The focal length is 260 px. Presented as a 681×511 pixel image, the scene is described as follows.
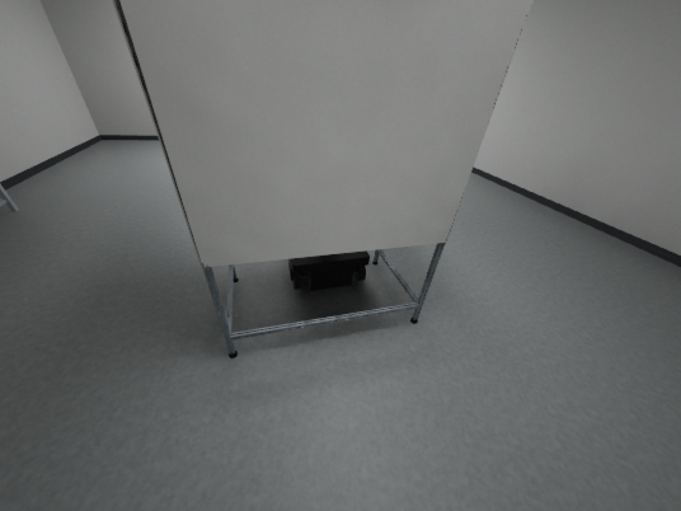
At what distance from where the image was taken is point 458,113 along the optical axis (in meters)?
1.093

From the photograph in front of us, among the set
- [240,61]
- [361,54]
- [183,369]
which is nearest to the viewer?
[240,61]

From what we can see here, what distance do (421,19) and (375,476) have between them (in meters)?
1.709

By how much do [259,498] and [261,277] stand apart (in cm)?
142.3

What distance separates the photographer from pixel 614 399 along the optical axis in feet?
4.675

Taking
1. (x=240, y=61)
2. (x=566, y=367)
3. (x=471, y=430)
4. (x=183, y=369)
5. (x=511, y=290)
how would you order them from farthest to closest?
(x=511, y=290) → (x=566, y=367) → (x=183, y=369) → (x=471, y=430) → (x=240, y=61)

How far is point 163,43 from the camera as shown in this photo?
29.10 inches

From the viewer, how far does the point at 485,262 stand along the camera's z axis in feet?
8.303

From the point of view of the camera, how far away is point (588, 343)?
1.757 meters

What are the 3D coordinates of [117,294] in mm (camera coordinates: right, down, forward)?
(-1613, 295, 1833)

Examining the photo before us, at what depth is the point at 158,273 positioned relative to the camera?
2.054 m

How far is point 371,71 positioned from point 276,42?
324mm

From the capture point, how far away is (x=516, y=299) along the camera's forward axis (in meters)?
2.099

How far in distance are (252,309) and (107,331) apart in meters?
0.868

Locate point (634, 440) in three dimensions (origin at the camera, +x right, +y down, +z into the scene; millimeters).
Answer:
(1452, 923, 1249)

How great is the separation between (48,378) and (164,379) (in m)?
0.588

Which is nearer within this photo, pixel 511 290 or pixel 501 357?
pixel 501 357

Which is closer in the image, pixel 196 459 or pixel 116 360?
pixel 196 459

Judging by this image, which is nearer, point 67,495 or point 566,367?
point 67,495

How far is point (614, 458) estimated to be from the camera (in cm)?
117.5

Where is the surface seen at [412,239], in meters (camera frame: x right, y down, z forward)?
(0.371, -0.069, 1.367)

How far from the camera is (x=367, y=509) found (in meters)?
0.953

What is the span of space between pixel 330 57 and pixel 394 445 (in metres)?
1.568
